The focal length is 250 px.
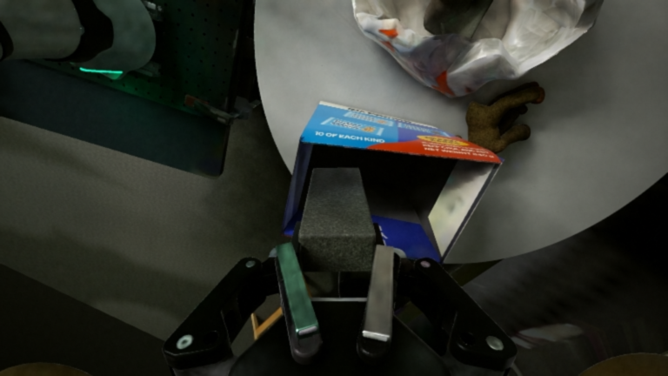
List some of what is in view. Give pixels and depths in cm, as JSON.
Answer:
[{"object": "dark grey block", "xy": [337, 239], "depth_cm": 16.2}]

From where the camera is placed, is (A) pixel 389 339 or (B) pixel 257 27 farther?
(B) pixel 257 27

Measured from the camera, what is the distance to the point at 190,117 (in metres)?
0.59

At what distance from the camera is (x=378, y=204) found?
1.563 feet

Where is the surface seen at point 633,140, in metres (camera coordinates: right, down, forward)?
(0.617, -0.098, 0.523)

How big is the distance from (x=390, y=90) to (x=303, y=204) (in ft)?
0.89

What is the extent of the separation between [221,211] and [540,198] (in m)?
1.79

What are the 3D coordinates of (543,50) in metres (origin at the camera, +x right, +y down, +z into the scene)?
(0.325, -0.213, 0.395)

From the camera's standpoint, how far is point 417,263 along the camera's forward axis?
143 mm

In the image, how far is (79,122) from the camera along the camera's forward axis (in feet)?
1.95

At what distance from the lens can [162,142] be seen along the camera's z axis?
2.020ft

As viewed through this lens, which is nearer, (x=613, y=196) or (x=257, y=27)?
(x=257, y=27)

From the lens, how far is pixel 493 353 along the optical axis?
9.6 cm

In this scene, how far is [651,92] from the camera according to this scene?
1.588ft

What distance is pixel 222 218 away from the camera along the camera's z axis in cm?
184.4

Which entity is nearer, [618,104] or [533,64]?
[533,64]

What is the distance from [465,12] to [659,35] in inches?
14.17

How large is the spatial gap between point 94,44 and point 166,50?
161 mm
